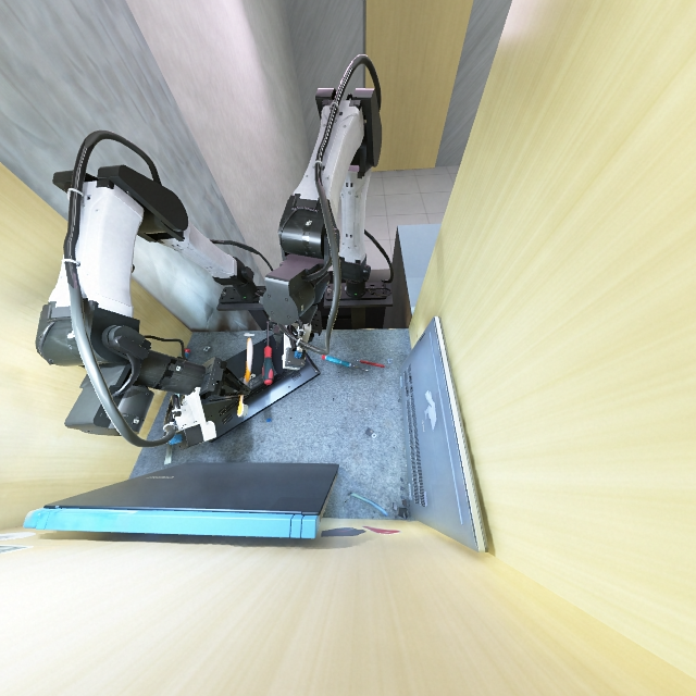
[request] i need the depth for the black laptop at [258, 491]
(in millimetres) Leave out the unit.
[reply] 325
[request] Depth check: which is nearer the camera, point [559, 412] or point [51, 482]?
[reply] point [559, 412]
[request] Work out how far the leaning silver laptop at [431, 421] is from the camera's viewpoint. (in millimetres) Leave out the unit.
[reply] 371
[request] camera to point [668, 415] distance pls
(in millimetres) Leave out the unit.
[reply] 105
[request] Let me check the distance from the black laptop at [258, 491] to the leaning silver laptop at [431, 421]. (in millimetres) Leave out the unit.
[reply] 289
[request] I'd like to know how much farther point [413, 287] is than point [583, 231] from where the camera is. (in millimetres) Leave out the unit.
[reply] 561
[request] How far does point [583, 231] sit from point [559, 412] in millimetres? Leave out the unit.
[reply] 125
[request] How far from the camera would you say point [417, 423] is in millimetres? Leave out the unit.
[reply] 433
